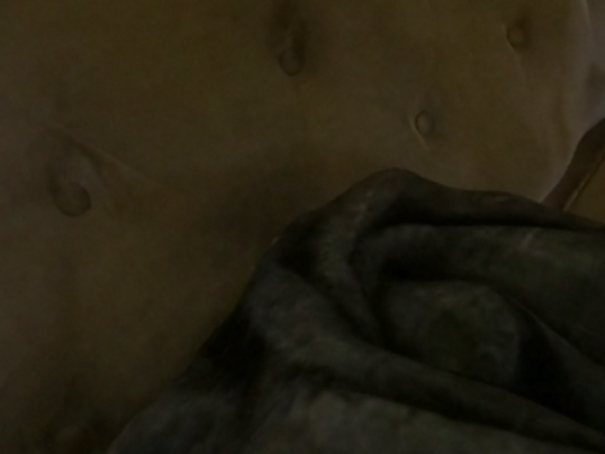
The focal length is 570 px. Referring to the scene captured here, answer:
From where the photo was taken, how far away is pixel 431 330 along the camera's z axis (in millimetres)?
202

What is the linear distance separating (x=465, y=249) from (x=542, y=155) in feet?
0.96

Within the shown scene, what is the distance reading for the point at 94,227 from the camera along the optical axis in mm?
306

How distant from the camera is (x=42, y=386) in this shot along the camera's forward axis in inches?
11.21

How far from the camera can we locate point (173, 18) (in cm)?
31.7

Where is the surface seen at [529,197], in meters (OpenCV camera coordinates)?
(0.209, -0.027, 0.501)

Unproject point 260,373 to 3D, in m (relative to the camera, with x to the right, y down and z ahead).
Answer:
(-0.012, 0.046, 0.182)

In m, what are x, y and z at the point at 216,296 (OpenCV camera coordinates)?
(-0.048, 0.041, 0.340)

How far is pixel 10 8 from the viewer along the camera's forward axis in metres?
0.28

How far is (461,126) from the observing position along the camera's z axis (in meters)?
0.45

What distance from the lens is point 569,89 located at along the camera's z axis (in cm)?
54.8

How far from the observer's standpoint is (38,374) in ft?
0.93

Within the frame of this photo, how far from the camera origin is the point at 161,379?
12.43 inches

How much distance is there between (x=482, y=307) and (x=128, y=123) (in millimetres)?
207
